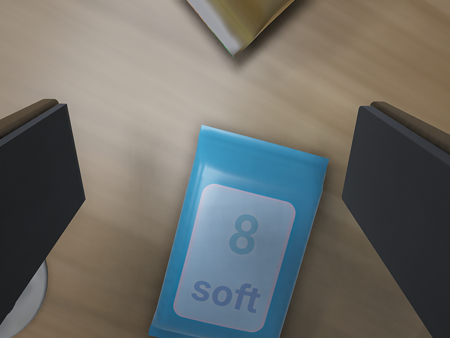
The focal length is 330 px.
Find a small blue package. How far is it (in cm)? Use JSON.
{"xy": [227, 207], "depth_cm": 13.0}
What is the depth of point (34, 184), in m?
0.07
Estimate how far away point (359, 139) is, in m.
0.09
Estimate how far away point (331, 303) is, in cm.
15.9
